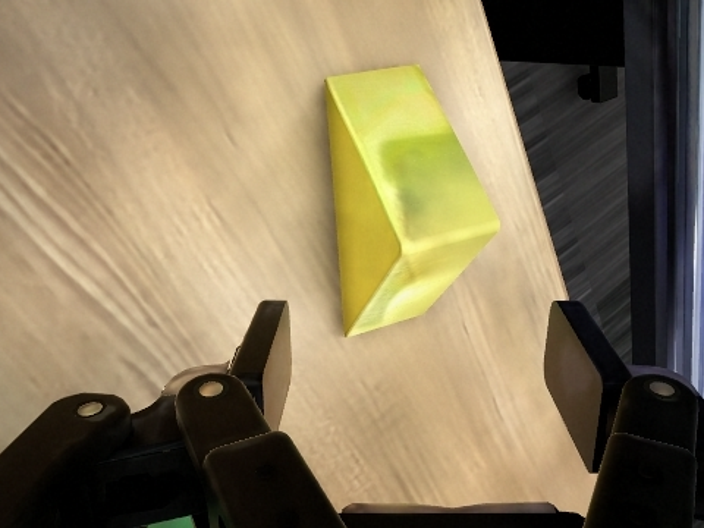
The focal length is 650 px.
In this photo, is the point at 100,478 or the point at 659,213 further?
the point at 659,213

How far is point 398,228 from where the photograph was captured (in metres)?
0.21

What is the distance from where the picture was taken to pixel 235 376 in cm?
12.0

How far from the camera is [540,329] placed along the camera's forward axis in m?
0.32

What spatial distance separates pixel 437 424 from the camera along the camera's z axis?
30.6cm

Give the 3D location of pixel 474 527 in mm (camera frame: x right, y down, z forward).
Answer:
(16, 35, 85)

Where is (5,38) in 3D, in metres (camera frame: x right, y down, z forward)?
(-0.097, -0.063, 0.185)

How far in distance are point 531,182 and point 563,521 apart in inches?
8.72

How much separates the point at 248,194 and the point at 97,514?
139 millimetres

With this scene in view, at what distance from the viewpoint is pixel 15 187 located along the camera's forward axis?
19.7 centimetres

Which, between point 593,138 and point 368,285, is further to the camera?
point 593,138

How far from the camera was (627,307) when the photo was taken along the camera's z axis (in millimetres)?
1890

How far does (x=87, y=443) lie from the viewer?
0.326ft

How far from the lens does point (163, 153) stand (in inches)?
8.41

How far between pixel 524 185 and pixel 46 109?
191mm

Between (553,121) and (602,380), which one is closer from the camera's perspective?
(602,380)

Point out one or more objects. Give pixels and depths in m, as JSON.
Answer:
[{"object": "yellow triangular block", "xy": [434, 197], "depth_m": 0.216}]

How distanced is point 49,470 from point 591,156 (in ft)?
5.64
